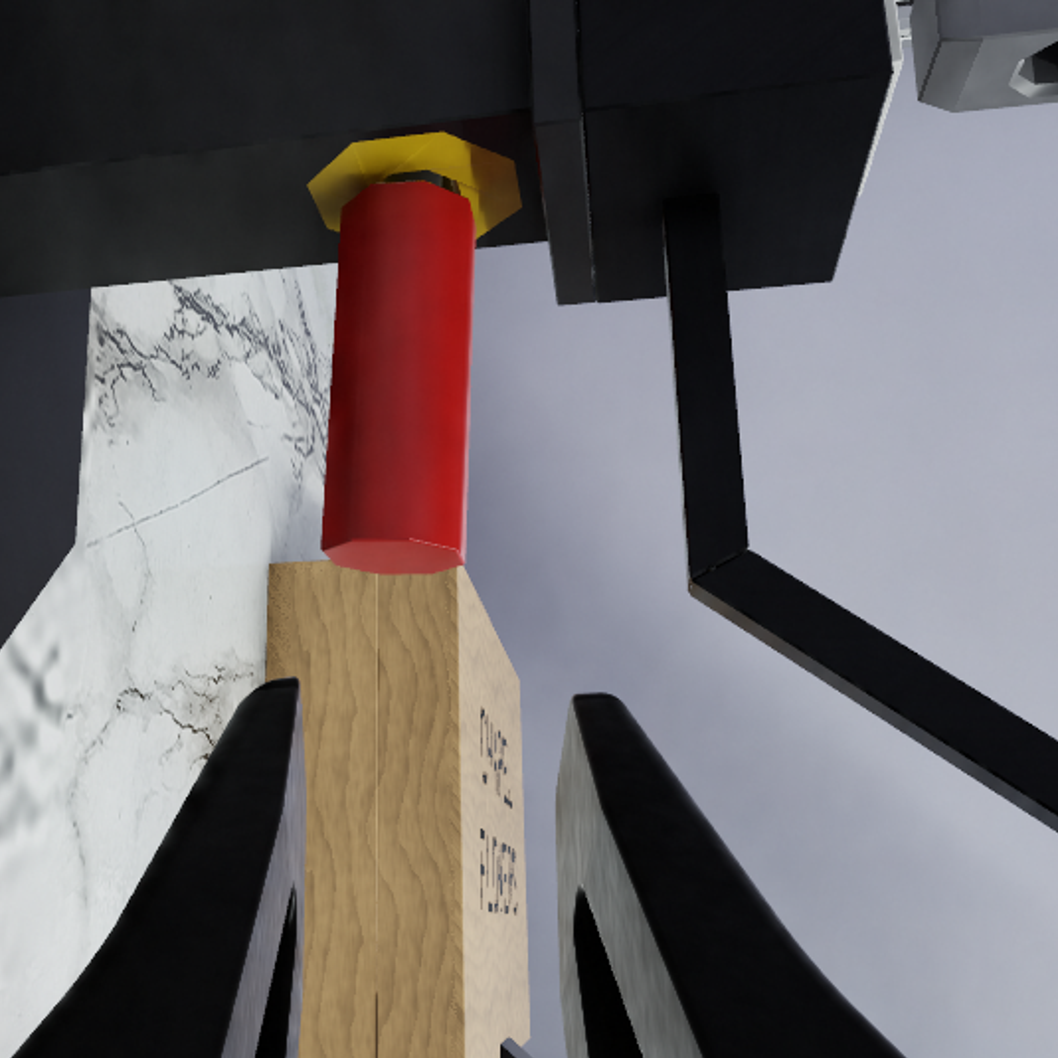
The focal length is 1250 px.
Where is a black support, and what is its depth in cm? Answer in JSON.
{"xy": [695, 218], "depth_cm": 13.6}
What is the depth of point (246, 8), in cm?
14.2
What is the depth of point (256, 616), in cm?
36.7
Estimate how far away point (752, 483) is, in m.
0.770
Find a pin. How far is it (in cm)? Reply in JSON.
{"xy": [408, 358], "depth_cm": 13.5}
